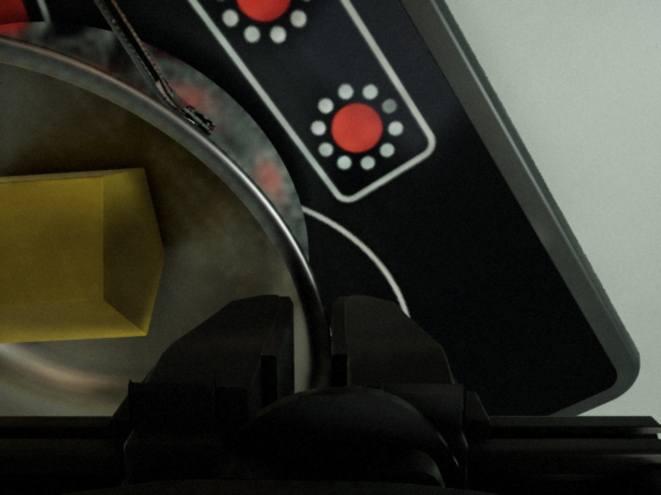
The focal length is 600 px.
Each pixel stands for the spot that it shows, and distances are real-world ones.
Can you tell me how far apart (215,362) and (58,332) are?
7.2cm

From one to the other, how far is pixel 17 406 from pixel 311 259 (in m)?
0.092

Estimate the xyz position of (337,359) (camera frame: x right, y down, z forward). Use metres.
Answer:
(0.001, 0.016, 0.085)

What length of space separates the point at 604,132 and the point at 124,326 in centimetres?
12.4

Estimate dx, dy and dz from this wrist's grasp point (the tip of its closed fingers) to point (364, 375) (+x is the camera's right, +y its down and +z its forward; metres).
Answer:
(0.008, -0.003, -0.046)

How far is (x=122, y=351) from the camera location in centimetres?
17.7

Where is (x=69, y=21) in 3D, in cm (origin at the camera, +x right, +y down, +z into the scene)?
(-5.8, -5.0, 13.3)

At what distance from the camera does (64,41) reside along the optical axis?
106 mm

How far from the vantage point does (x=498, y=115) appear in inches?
5.65

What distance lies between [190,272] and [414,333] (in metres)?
0.086

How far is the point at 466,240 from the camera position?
0.159m

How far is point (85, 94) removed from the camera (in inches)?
5.49

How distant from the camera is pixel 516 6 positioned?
5.30 inches

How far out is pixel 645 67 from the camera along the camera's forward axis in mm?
141

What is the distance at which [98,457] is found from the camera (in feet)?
0.249

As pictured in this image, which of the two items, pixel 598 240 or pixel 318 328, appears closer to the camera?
pixel 318 328

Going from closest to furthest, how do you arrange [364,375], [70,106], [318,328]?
1. [364,375]
2. [318,328]
3. [70,106]

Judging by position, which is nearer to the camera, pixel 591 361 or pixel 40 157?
pixel 40 157

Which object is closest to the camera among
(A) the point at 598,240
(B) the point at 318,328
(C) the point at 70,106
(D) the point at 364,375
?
(D) the point at 364,375

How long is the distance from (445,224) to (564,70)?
0.152 feet

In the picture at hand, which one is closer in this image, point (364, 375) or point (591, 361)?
point (364, 375)

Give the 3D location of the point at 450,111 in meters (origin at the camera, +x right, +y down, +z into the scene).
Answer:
(0.028, -0.032, 0.142)

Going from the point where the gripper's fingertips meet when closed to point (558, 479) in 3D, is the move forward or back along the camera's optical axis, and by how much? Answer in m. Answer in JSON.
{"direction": "back", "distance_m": 0.043}

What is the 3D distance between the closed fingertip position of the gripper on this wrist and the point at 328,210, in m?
0.044

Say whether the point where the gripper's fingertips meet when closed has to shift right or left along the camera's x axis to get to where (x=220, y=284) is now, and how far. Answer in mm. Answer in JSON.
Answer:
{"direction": "left", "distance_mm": 27}

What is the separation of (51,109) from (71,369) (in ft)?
0.259

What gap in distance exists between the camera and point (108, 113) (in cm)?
14.2
